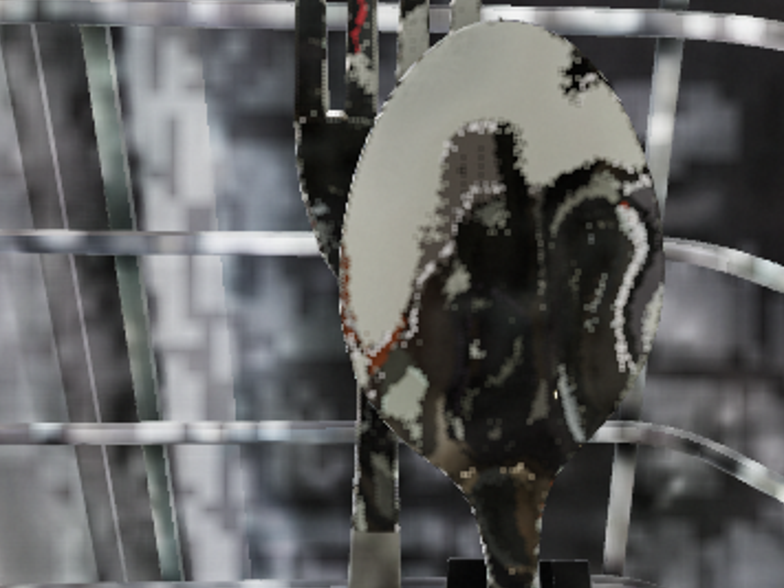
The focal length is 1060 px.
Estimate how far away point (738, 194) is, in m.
0.184
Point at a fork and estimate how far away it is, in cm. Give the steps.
Pixel: (322, 181)
Edge pixels: (295, 64), (378, 64)
Size in pixels = 378 − 295 = 83 px
True size ≈ 1.0 cm
Depth = focal length × true size ÷ size in pixels = 1060 × 1.0 ÷ 83 = 12.8 cm
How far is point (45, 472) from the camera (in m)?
0.186
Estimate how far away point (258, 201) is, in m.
0.179
